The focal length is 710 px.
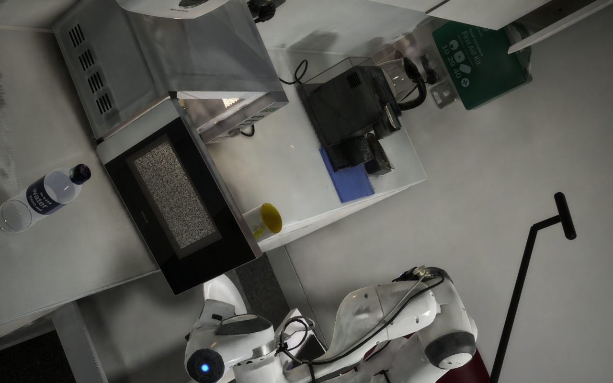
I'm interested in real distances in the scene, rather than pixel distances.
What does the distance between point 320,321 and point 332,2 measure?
1.658 meters

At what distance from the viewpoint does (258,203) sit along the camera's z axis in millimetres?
1930

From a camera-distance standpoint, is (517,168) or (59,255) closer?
(59,255)

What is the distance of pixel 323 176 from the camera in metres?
2.273

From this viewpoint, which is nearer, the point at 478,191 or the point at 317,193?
the point at 317,193

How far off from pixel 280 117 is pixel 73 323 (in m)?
0.964

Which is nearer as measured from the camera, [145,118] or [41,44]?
[145,118]

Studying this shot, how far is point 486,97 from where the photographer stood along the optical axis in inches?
105.50

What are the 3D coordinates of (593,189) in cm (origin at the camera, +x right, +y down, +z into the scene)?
(106.8, -0.8, 264.8)

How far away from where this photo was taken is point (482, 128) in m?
2.824

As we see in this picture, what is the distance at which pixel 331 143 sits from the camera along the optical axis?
2322 mm

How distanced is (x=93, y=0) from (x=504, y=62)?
164.3cm

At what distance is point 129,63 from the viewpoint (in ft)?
4.713

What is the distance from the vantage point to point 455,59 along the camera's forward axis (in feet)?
8.871

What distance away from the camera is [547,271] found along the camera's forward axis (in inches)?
109.14

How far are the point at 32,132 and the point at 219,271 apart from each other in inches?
18.18

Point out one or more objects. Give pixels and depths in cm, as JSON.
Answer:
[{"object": "black coffee machine", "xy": [341, 129], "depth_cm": 229.6}, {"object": "wall cupboard door", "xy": [556, 27], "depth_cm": 204.4}, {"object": "water bottle", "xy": [19, 211], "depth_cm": 123.0}, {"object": "silver microwave", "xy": [245, 88], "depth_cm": 162.6}, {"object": "blue cloth", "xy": [357, 184], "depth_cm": 243.1}]

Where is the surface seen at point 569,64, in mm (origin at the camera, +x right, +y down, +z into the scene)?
(972, -470, 2633)
